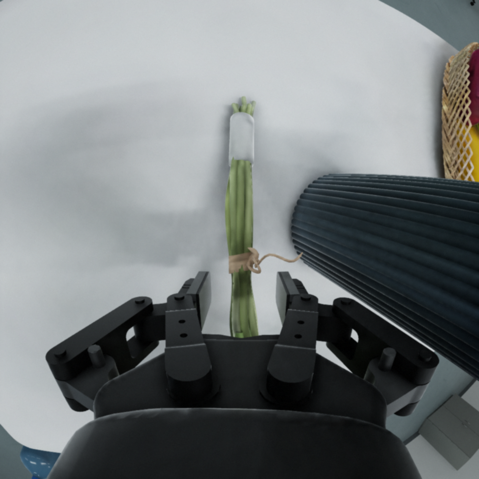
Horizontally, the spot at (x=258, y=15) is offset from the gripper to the right.
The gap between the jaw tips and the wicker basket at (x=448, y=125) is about 33.5 cm.
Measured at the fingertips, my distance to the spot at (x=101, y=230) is 12.1 cm.
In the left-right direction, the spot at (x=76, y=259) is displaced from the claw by 13.9 cm to the left.
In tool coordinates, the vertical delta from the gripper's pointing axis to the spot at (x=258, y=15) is 22.9 cm up.
